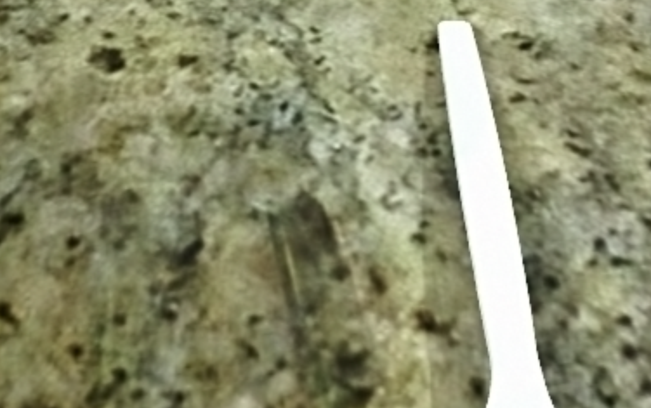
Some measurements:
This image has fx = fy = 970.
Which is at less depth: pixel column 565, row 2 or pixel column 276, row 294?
pixel column 276, row 294
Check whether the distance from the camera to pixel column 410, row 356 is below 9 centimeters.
nope
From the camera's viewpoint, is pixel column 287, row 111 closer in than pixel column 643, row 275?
nope
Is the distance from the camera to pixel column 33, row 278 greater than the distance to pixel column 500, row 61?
nope
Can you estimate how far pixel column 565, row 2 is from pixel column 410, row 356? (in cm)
12.3
